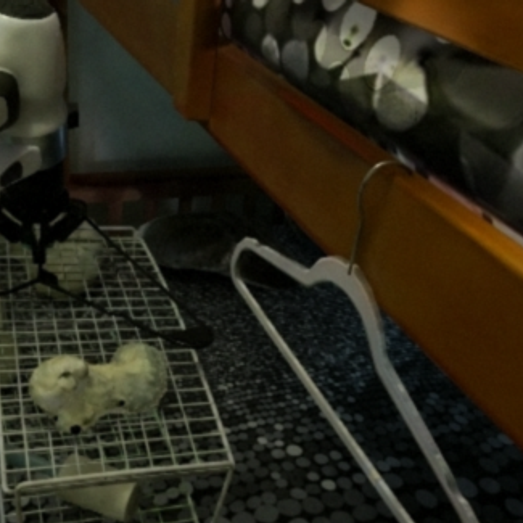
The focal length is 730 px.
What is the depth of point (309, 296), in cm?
178.8
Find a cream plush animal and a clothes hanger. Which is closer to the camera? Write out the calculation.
Cream plush animal: pixel (126, 391), depth ~ 80.1 cm
Clothes hanger: pixel (359, 290), depth ~ 54.9 cm
Depths: 54.9 < 80.1
Closer to the camera: clothes hanger
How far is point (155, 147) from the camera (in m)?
2.06
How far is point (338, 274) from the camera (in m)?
0.57
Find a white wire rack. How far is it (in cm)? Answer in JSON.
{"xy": [18, 515], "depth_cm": 74.3}
